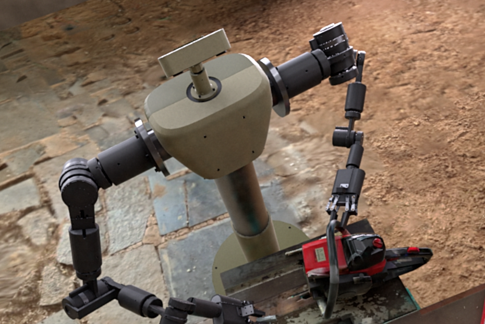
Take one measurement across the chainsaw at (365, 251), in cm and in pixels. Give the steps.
Real size ≈ 10.6 cm
Edges: (361, 233), (369, 267)
Size in the image = sqrt((369 - 361)^2 + (267 - 233)^2) = 35 px
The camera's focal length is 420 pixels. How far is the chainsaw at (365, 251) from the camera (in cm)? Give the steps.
Depth = focal length * real size / size in the image = 420 * 10.6 / 35 = 127.2 cm
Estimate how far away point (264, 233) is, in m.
1.575
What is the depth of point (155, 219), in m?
2.837
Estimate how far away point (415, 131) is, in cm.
288.7
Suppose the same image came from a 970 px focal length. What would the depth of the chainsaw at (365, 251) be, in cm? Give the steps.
Depth = focal length * real size / size in the image = 970 * 10.6 / 35 = 293.8 cm
